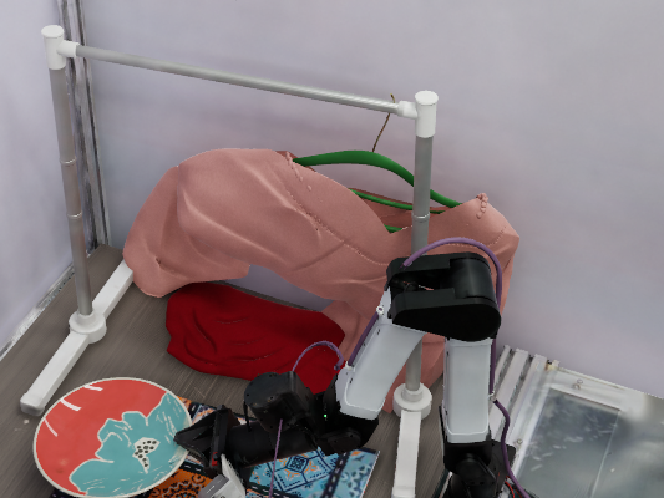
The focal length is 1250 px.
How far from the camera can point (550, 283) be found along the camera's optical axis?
187.2 centimetres

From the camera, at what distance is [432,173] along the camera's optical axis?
5.995ft

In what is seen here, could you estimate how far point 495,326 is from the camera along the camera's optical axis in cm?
146.2

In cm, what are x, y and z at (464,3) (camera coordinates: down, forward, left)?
(-32.0, 163.3, -17.2)

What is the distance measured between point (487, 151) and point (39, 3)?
2.262 feet

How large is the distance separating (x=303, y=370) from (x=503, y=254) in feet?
1.247

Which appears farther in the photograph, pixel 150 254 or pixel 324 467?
pixel 150 254

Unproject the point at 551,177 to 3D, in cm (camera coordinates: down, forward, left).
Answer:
(-10.0, 175.2, -30.6)

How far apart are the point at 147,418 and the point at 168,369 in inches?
7.18

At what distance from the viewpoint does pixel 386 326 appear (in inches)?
58.40

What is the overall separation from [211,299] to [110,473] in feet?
1.355

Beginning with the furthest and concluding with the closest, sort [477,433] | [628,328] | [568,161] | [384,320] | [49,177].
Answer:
1. [49,177]
2. [628,328]
3. [568,161]
4. [477,433]
5. [384,320]

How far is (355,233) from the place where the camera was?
1677 mm

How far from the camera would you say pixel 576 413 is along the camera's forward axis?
187.4 cm

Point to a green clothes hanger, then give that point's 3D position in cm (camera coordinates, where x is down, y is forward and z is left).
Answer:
[383,163], at (-11.2, 164.3, -6.7)

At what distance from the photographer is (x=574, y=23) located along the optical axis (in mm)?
1590

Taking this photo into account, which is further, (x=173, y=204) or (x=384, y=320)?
(x=173, y=204)

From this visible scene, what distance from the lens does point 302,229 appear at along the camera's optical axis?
171.1 centimetres
